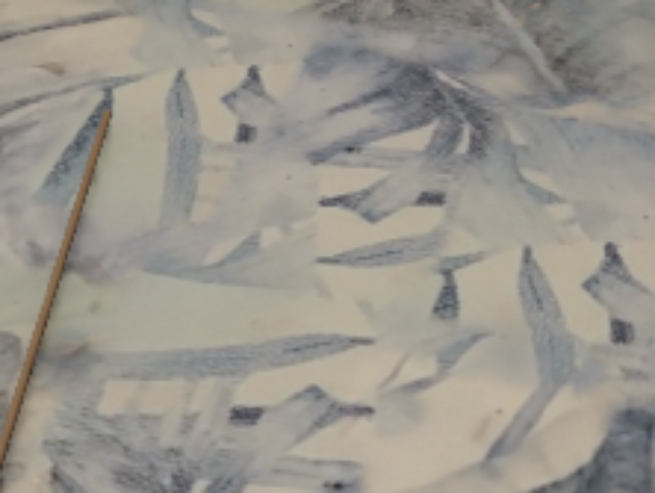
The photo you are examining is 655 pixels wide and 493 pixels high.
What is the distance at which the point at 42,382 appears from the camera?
424 mm

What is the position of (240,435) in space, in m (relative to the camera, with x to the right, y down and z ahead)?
(-0.022, 0.048, 0.405)

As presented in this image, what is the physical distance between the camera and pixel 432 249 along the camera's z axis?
44.5 centimetres

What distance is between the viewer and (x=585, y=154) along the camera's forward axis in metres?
0.467

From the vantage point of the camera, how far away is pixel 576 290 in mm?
429

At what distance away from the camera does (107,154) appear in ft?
1.592

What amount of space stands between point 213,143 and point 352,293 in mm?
79

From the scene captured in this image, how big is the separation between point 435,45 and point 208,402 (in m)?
0.159

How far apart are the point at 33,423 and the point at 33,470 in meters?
0.015

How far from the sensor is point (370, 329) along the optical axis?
16.78 inches

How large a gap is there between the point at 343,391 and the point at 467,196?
80 mm

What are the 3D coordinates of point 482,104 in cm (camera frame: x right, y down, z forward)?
(4.9, -4.5, 48.7)

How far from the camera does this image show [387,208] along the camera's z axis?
458mm

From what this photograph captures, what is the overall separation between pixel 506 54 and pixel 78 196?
14.5cm

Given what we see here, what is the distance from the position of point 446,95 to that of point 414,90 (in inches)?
0.43

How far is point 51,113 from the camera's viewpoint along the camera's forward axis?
501mm

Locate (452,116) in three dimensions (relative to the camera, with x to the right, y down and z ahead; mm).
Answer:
(39, -41, 484)

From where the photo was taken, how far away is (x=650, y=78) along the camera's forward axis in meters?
0.489
